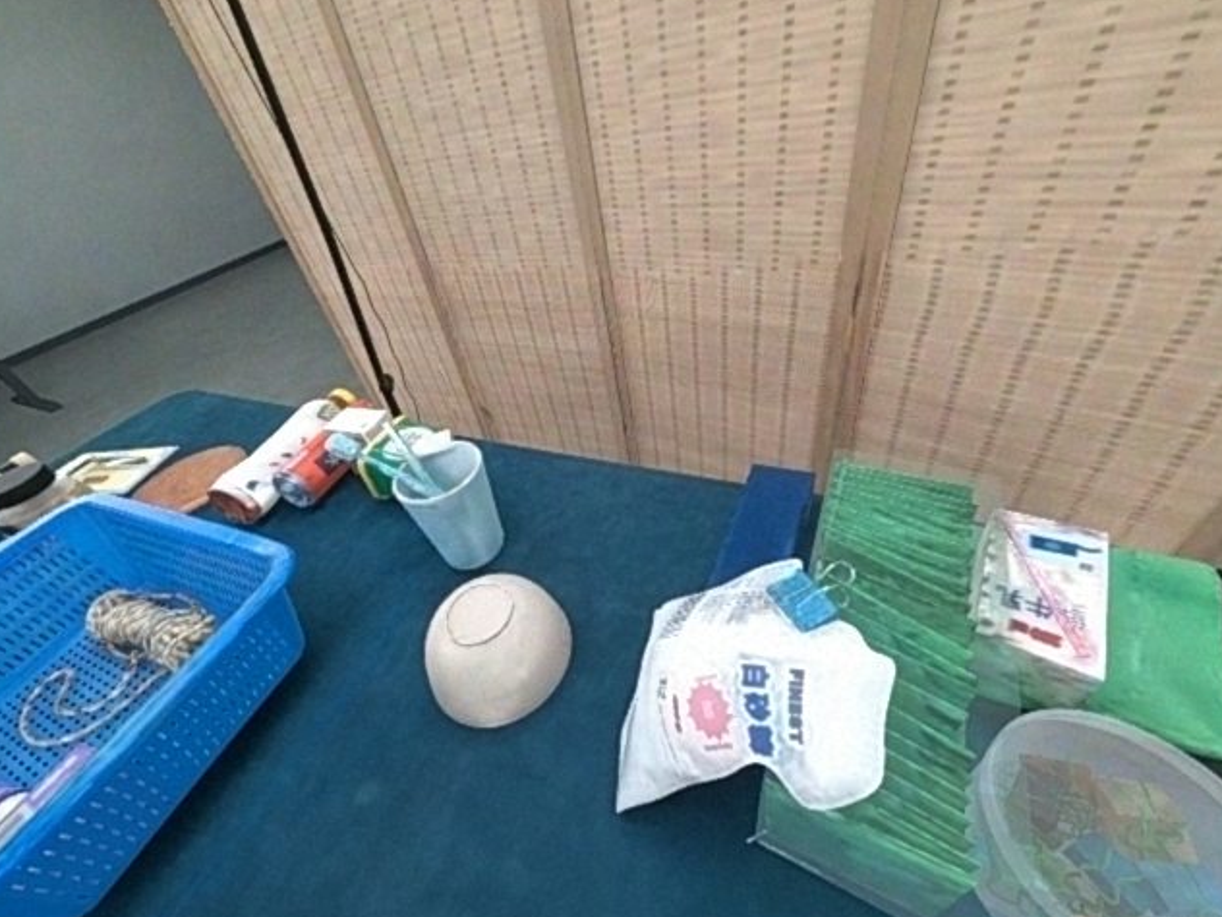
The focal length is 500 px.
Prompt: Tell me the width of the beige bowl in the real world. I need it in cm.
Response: 11.2 cm

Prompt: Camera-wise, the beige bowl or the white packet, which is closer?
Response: the white packet

